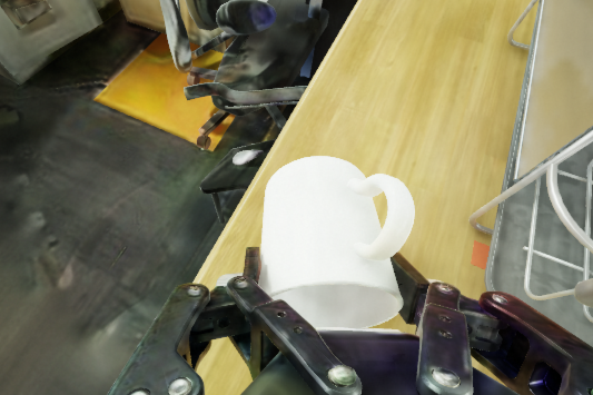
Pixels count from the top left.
Does the TCP fall short of the grey dish rack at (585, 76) after 1.3 centimetres along its heading? (yes/no)
Answer: Yes.
Determine whether the grey dish rack is positioned to the right of the gripper in the frame. (yes/no)
Answer: Yes.
